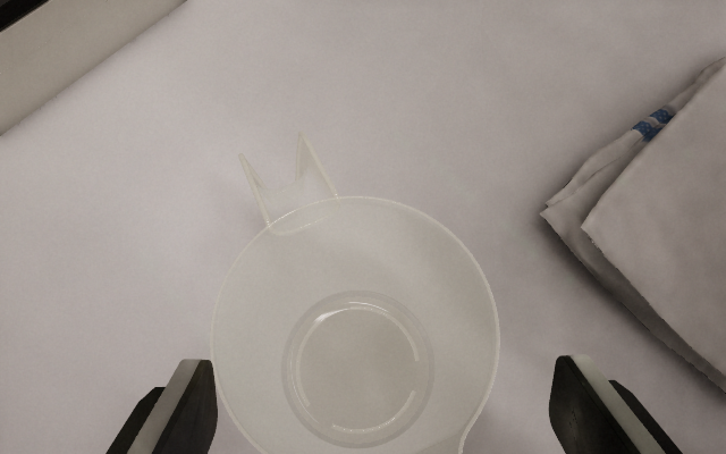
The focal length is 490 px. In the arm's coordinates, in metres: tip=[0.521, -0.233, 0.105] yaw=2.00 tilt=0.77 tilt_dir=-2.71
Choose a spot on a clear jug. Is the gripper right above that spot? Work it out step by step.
Clear jug: at (386, 285)
Going straight down, the gripper lands at: (375, 385)
Offset right in the picture: about 0.004 m
Offset up in the picture: about 0.040 m
Picture right, in the arm's axes = (cos(yaw), sin(yaw)) = (cos(2.00), sin(2.00)) = (-0.416, 0.909)
Picture up, in the arm's axes = (-sin(yaw), cos(yaw)) = (-0.909, -0.416)
Move = offset right * picture right + offset up * picture up = 0.004 * (-0.416, 0.909) + 0.040 * (-0.909, -0.416) = (-0.038, -0.013) m
New position = tip + move = (0.521, -0.233) + (-0.038, -0.013) = (0.483, -0.246) m
Distance to move = sqrt((-0.038)^2 + (-0.013)^2) = 0.040 m
Lined up (within 0.02 m)? 0.040 >= 0.02, so no
